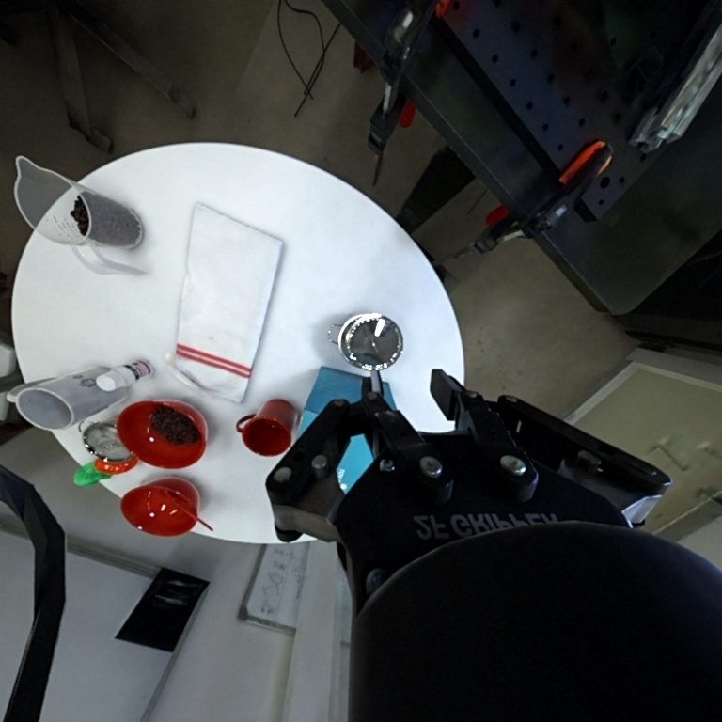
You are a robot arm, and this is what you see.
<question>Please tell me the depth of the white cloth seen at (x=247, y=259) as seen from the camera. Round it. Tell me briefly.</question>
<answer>15 in from the camera.</answer>
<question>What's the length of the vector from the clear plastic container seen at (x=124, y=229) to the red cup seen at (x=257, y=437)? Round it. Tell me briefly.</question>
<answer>~16 in</answer>
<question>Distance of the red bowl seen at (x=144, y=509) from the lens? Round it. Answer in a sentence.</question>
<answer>I'd estimate 20 in.</answer>
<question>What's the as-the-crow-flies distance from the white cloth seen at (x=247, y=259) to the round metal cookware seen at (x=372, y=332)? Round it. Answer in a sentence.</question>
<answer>It's about 10 in.</answer>
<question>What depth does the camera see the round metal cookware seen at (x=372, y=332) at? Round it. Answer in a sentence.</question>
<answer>The camera is 14 in from the round metal cookware seen at (x=372, y=332).</answer>
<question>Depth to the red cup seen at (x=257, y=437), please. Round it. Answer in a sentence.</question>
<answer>It's 17 in away.</answer>
